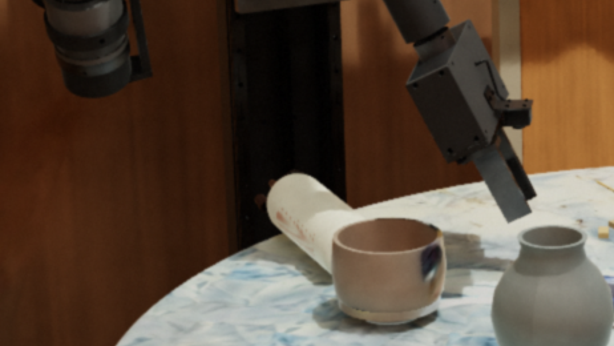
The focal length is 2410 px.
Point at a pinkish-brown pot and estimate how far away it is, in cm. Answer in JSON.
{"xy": [376, 268], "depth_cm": 213.5}
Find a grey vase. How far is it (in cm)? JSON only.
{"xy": [530, 304], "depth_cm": 200.5}
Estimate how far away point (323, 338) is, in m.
2.149
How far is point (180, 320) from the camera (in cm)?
220.0
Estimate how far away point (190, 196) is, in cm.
308.4
